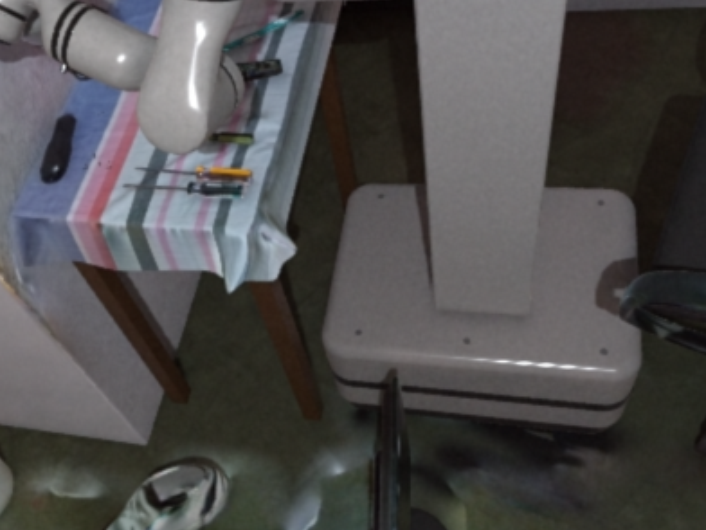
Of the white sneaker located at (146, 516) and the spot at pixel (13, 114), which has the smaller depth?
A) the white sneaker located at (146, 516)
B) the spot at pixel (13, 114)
B)
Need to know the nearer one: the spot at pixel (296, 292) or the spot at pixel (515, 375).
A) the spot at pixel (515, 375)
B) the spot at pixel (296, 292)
A)
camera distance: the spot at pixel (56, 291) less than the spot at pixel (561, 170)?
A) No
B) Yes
B)
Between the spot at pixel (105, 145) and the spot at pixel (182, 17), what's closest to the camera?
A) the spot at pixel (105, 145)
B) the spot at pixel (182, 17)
B)
